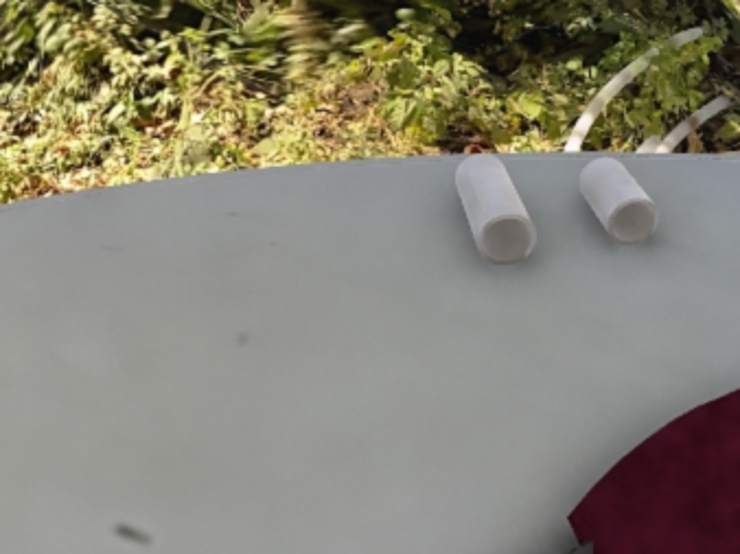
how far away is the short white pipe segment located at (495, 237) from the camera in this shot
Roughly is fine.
22 centimetres
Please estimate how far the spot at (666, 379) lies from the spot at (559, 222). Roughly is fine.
9 centimetres
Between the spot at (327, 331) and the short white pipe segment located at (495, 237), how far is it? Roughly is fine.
7 centimetres
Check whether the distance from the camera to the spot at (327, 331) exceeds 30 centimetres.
no
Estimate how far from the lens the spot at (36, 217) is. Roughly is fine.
27 centimetres
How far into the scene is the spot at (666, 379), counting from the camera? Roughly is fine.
16 centimetres
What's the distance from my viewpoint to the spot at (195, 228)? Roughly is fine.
25 centimetres
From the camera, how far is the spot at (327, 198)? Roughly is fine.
26 centimetres
